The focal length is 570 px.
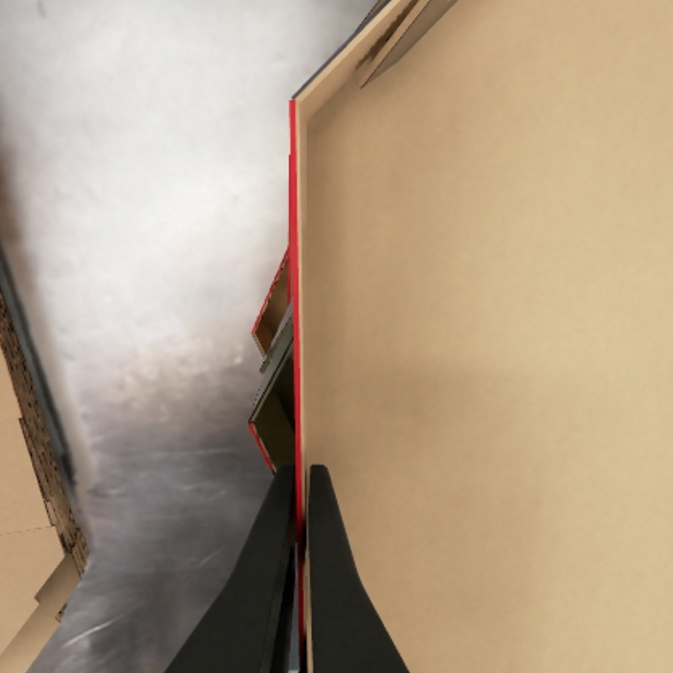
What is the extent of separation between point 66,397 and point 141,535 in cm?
8.9

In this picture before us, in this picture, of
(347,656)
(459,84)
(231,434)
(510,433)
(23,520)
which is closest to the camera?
(347,656)

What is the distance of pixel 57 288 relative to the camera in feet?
0.90

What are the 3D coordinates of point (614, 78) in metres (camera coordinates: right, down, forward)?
(0.062, -0.058, 0.126)

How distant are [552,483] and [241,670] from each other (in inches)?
4.12

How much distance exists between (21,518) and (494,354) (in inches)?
9.08

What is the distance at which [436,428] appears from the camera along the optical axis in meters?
0.14

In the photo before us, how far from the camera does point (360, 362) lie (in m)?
0.14

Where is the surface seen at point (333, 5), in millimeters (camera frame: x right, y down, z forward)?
(-1, -148, 250)

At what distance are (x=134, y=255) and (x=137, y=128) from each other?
0.194 ft

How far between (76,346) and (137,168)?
3.70 inches

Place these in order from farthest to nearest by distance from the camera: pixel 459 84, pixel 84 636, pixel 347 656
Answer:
pixel 84 636, pixel 459 84, pixel 347 656

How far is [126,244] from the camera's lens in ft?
0.89

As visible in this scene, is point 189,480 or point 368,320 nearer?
point 368,320

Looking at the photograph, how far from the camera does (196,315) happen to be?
0.28 m

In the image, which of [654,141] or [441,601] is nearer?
[654,141]

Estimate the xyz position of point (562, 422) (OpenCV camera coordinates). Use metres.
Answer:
(0.058, 0.022, 0.148)

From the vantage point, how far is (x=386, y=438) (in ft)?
0.47

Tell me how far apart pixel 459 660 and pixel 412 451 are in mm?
69

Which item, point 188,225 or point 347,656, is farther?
point 188,225

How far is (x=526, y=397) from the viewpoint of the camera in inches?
5.69

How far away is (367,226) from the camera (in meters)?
0.13

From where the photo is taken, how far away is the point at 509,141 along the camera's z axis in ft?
0.42
